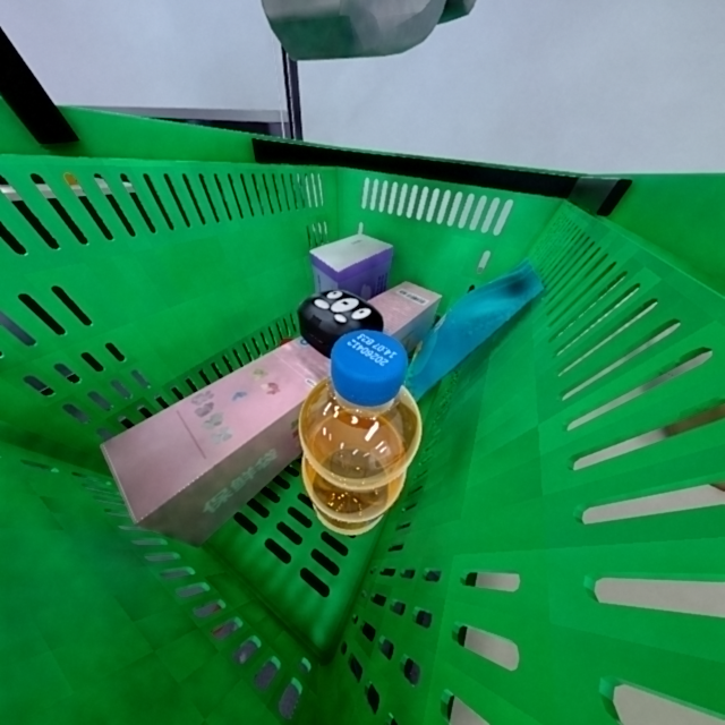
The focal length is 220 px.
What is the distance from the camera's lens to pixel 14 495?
89 millimetres

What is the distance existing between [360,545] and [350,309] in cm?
17.5

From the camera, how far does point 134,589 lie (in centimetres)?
8.7

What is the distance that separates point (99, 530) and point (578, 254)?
267mm

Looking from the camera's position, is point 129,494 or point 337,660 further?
point 337,660

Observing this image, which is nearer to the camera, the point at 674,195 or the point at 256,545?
the point at 674,195

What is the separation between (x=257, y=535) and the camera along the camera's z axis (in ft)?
0.537

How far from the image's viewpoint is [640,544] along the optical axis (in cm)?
3.4

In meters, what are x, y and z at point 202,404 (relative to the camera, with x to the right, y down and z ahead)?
(-0.091, 0.024, 0.125)

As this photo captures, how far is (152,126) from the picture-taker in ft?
0.450

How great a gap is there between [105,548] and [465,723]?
5.98 inches

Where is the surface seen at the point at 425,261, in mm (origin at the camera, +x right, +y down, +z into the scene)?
(80, -129, 280)

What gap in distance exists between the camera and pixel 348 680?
9.6 centimetres

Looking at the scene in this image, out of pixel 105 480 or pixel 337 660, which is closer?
pixel 337 660

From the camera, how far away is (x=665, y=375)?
21.2 centimetres

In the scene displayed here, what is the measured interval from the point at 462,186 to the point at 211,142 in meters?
0.229

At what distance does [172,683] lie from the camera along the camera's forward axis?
6.6 cm
